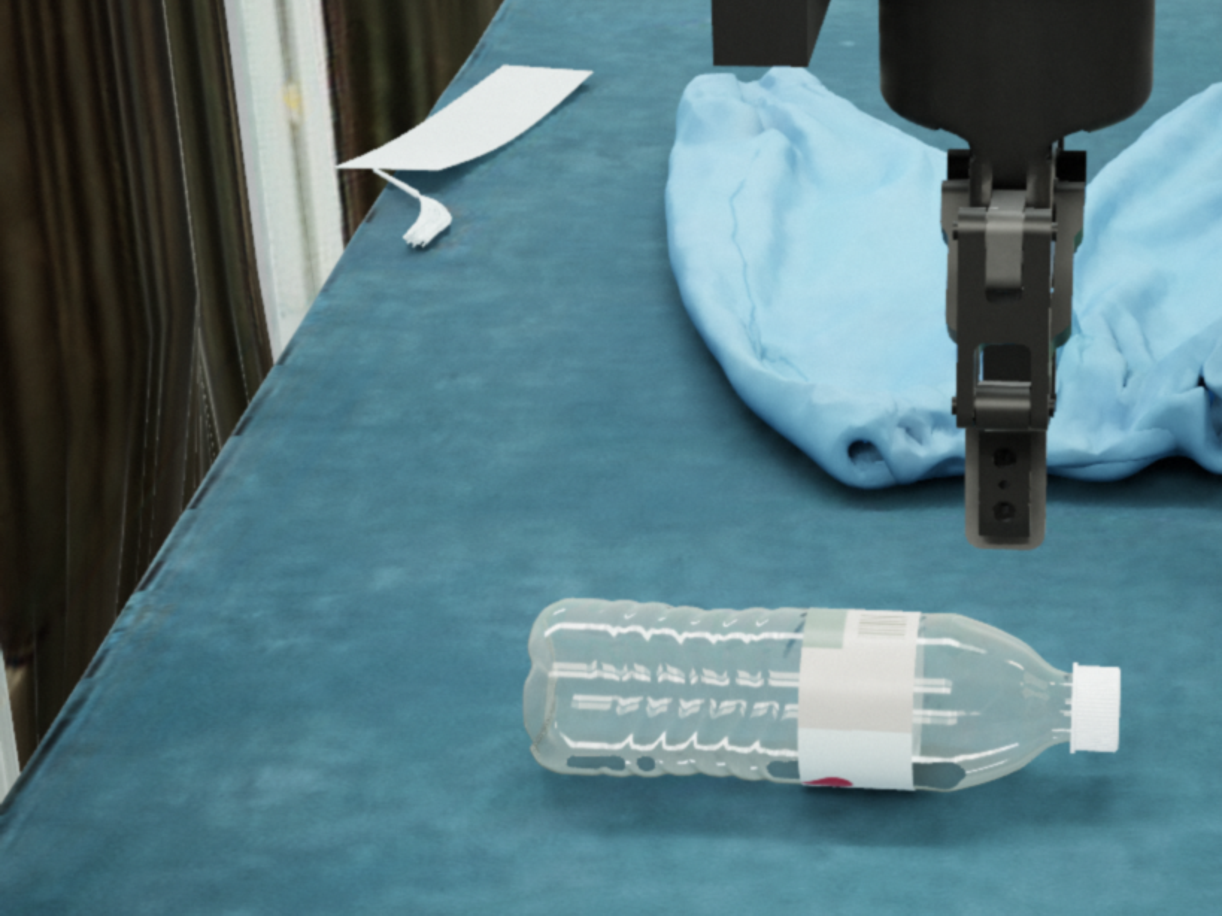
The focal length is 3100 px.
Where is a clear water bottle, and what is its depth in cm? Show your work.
Location: (634, 719)
Opposite edges: (525, 684), (1071, 708)
Span in pixels = √((1071 − 525)² + (708 − 684)²) = 547 px
Real span ≈ 19.6 cm
Depth = focal length × real span / span in pixels = 3100 × 19.6 / 547 = 111.1 cm
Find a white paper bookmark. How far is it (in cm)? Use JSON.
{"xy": [451, 133], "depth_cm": 181.8}
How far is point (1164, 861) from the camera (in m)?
1.088
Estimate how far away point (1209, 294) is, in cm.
152.3
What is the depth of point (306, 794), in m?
1.143
